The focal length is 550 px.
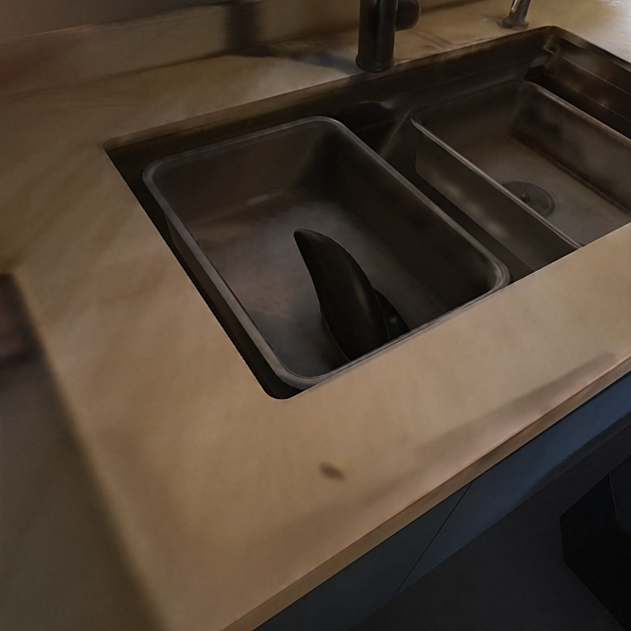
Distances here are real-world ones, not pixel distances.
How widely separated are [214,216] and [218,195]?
29 millimetres

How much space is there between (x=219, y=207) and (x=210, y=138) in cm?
8.3

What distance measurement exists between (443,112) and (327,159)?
0.676 ft

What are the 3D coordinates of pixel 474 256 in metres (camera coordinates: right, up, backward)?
(0.159, 0.060, -0.546)

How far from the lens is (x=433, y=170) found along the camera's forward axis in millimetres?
773

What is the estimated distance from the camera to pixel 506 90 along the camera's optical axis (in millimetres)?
832

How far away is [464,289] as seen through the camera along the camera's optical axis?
1.886ft

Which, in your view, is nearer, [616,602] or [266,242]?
[266,242]

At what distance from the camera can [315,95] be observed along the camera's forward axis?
68.4 cm

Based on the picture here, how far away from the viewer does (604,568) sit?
37.35 inches

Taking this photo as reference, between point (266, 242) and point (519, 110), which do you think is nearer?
point (266, 242)

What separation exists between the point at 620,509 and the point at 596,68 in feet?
2.279

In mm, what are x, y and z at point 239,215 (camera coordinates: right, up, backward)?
(-96, 125, -687)

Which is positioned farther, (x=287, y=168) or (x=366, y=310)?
(x=287, y=168)

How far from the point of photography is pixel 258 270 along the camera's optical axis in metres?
0.628

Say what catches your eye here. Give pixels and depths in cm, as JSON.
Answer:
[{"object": "kitchen tap", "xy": [394, 13], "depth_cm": 66.2}, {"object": "short cylinder", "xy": [519, 20], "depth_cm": 81.4}]

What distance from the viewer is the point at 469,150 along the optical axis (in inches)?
33.77

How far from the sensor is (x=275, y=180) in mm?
698
